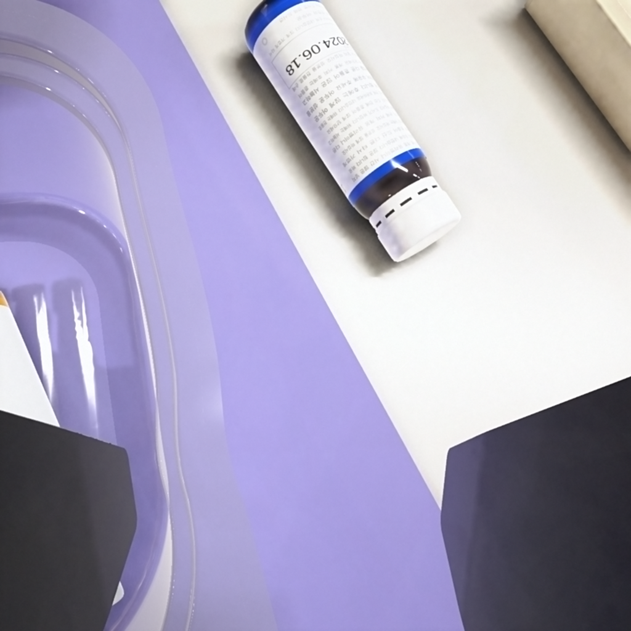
The white bottle at (318, 87) lies at a distance from the spot at (473, 148) of about 56 millimetres.
From where the picture was taken, the white bottle at (318, 87) is about 185 millimetres away.
From the lens, the spot at (586, 245) is about 212 millimetres away.
The distance separating the spot at (586, 245) and the spot at (480, 189) is roughly 36 millimetres.
The z-distance from the camera to the spot at (331, 193) is 203 millimetres.
From the spot at (245, 493) to the spot at (331, 193) it is 87 millimetres.
